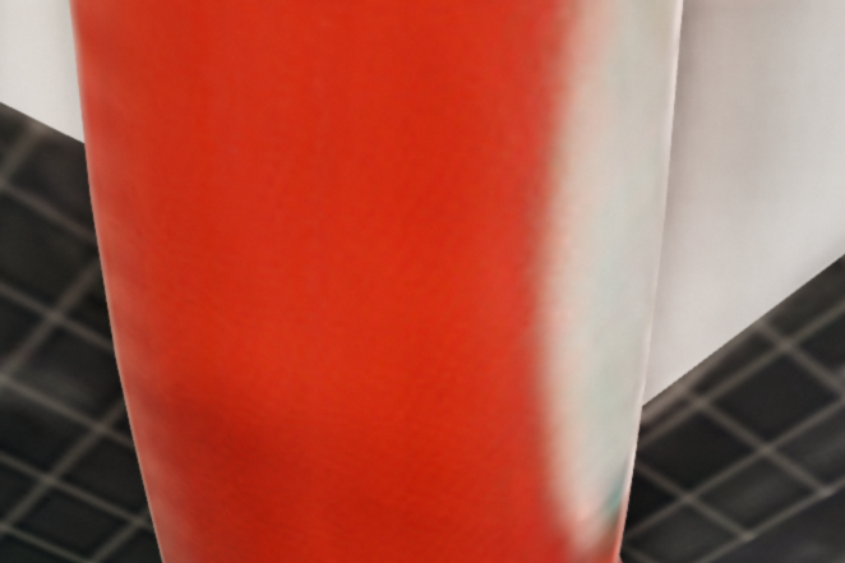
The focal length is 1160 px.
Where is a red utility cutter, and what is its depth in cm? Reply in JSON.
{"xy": [456, 460], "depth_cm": 8.5}
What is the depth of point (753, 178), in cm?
9.0
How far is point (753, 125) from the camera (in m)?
0.087
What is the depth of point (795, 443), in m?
0.112
